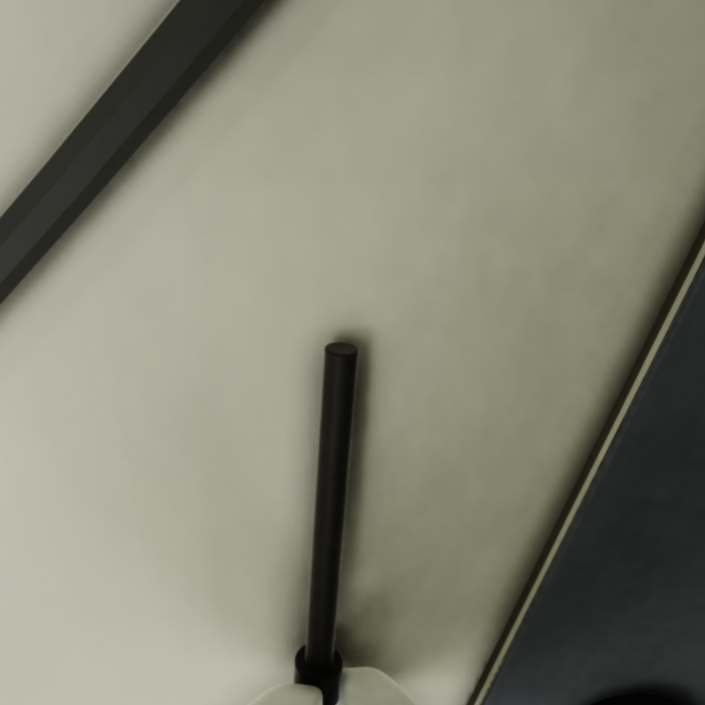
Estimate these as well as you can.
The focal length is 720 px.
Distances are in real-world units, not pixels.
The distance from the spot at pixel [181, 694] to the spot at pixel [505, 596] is 39 millimetres.
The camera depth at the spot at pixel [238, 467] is 70 millimetres.
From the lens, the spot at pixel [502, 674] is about 79 millimetres away.
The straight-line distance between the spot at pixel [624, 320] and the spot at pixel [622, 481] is 15 millimetres.
